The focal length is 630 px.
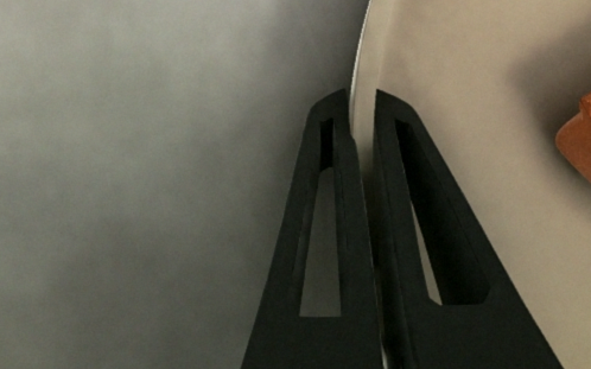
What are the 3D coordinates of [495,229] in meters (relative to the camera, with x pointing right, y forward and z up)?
(0.046, 0.143, -0.010)

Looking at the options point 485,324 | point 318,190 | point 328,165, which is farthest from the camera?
point 318,190

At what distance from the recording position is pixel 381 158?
102 mm

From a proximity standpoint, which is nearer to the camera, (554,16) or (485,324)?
(485,324)

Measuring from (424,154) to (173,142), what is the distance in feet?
0.192

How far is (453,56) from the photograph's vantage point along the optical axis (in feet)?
0.476

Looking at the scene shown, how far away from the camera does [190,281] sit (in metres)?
0.135

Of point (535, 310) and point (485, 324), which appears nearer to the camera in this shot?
point (485, 324)

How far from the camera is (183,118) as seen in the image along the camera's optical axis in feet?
0.452

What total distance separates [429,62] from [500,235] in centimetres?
4.3

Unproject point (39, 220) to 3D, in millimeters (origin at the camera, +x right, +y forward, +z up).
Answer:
(-51, 130, -7)

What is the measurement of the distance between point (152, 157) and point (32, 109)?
2.5 cm

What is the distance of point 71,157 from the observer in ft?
0.435

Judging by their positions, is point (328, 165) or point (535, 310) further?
point (535, 310)

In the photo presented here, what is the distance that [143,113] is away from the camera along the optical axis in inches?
5.36

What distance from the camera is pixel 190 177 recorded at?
0.137 metres

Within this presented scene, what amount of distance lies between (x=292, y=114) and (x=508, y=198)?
54 mm

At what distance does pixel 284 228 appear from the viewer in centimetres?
9.0

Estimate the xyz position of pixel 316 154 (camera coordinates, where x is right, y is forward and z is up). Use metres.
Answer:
(0.004, 0.108, 0.005)

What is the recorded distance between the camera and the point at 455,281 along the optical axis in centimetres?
9.3

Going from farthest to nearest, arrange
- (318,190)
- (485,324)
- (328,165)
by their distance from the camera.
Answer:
(318,190) → (328,165) → (485,324)
